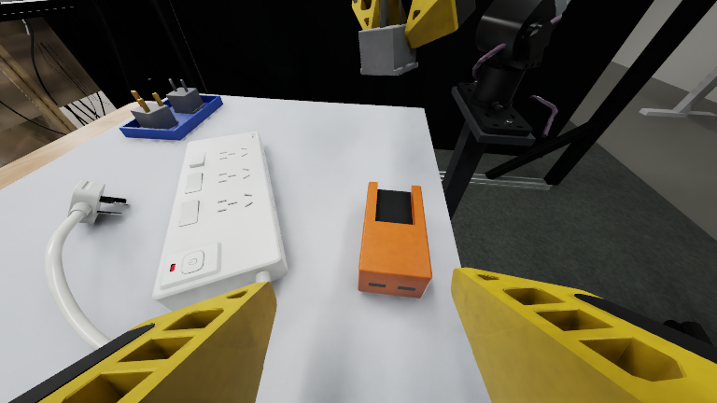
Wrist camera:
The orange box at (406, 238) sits eighteen centimetres from the camera.
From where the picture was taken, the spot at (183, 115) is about thirty-nine centimetres away.
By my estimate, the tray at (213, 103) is forty centimetres from the camera.
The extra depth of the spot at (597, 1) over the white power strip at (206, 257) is seventy-four centimetres.
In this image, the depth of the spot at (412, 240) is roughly eighteen centimetres.
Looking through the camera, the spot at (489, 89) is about thirty-seven centimetres away.
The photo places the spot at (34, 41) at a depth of ninety-six centimetres.
